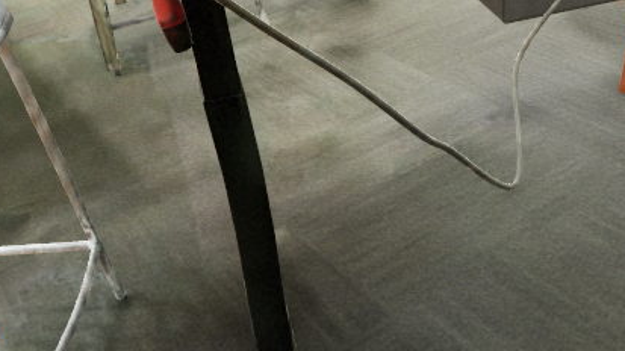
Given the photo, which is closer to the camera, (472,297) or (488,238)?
(472,297)

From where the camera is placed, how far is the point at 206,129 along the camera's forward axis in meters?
2.022

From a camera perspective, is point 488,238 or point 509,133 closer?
point 488,238

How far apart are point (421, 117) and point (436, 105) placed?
0.214 ft

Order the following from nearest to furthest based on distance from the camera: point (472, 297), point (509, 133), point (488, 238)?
point (472, 297), point (488, 238), point (509, 133)

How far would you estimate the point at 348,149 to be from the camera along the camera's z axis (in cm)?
185.9

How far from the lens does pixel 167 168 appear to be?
1.888 metres

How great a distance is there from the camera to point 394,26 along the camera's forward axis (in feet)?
7.850

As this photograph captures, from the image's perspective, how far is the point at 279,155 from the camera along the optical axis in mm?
1876

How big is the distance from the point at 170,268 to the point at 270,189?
30.4cm

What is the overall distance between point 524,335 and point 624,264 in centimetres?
25.1

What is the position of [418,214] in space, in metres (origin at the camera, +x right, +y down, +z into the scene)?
(0.211, 0.077, 1.623)

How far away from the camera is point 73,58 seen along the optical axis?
251.4cm

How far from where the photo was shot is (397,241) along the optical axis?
156.0 cm

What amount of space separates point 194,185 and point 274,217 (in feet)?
0.796

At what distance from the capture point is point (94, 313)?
4.891 ft

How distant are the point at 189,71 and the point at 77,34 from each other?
595mm

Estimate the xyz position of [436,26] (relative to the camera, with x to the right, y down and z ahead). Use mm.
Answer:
(358, -432, 2353)

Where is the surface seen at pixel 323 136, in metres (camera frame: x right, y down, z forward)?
(0.024, -0.092, 1.919)

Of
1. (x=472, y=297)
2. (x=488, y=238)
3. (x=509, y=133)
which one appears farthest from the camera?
(x=509, y=133)

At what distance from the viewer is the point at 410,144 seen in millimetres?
1842

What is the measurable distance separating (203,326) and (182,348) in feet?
0.198
